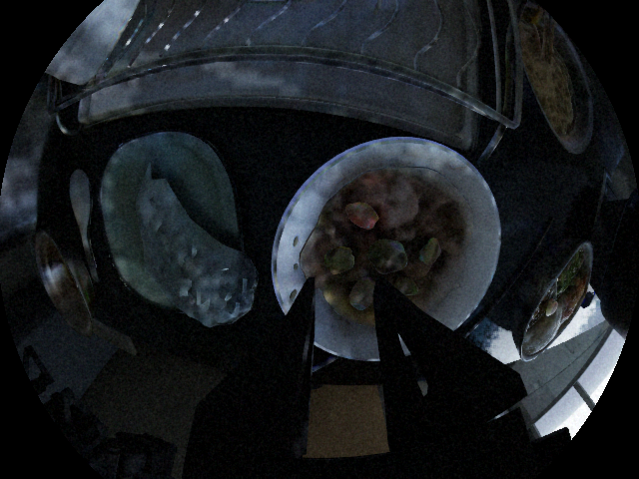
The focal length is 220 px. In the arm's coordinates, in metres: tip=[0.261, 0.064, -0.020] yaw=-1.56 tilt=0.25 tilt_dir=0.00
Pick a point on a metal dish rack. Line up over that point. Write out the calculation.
Metal dish rack: pixel (486, 111)
Spot straight below the gripper: (337, 250)
Offset right in the picture ~ 0.083 m
Offset up in the picture ~ 0.096 m
Picture right, in the arm's axes = (cos(yaw), sin(yaw)) = (cos(-1.56), sin(-1.56)) = (0.011, -1.000)
Picture up, in the arm's axes = (-sin(yaw), cos(yaw)) = (1.000, 0.011)
Move = offset right * picture right + offset up * picture up = 0.083 * (0.011, -1.000) + 0.096 * (1.000, 0.011) = (0.097, -0.082) m
Target = tip + move = (0.261, 0.064) + (0.097, -0.082) = (0.358, -0.018) m
Distance to move = sqrt(0.097**2 + (-0.082)**2) = 0.127 m
Lined up already (within 0.02 m)? 0.127 >= 0.02, so no
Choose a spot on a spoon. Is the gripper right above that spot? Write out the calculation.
Spoon: pixel (81, 203)
Spot straight below the gripper: (337, 250)
Offset right in the picture ~ -0.309 m
Offset up in the picture ~ 0.044 m
Picture right, in the arm's axes = (cos(yaw), sin(yaw)) = (cos(-1.56), sin(-1.56)) = (0.011, -1.000)
Picture up, in the arm's axes = (-sin(yaw), cos(yaw)) = (1.000, 0.011)
Move = offset right * picture right + offset up * picture up = -0.309 * (0.011, -1.000) + 0.044 * (1.000, 0.011) = (0.041, 0.309) m
Target = tip + move = (0.261, 0.064) + (0.041, 0.309) = (0.302, 0.373) m
Distance to move = sqrt(0.041**2 + 0.309**2) = 0.312 m
Lined up (within 0.02 m)? 0.312 >= 0.02, so no
